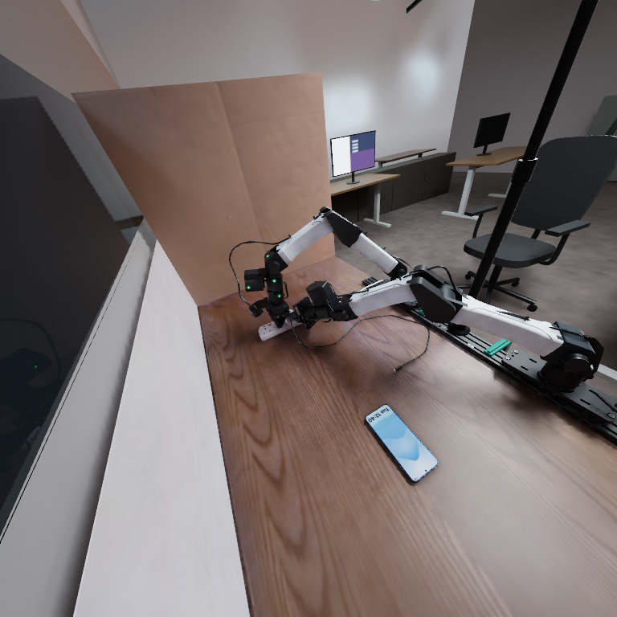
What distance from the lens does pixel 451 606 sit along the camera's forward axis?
33.4 centimetres

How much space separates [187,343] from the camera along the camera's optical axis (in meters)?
0.68

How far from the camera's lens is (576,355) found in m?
0.44

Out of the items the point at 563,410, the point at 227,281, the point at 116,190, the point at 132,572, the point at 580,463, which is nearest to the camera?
the point at 132,572

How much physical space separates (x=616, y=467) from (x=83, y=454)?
0.88m

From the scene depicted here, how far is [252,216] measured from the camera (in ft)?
3.43

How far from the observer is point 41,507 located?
0.20m

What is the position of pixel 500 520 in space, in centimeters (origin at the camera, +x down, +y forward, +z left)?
(37.7, 39.5, -34.1)

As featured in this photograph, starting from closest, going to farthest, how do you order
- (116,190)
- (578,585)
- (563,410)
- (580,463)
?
(578,585)
(580,463)
(563,410)
(116,190)

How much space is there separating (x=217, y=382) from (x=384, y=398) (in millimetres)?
521

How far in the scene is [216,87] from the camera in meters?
0.79

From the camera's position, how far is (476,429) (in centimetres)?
51.4

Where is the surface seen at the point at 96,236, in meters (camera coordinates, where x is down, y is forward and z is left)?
(-0.167, 0.517, 0.493)

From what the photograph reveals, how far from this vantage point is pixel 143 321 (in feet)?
1.48

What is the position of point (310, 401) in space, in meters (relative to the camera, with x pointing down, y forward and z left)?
(0.262, 0.630, -0.006)

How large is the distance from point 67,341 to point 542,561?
0.79 metres

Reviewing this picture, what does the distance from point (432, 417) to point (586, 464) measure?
26.7cm

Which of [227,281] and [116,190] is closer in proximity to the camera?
[116,190]

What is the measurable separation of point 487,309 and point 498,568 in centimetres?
44.6

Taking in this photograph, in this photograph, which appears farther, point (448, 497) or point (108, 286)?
point (108, 286)

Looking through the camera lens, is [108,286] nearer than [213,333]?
Yes

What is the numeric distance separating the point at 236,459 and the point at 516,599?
0.53 meters

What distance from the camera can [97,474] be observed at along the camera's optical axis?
264mm
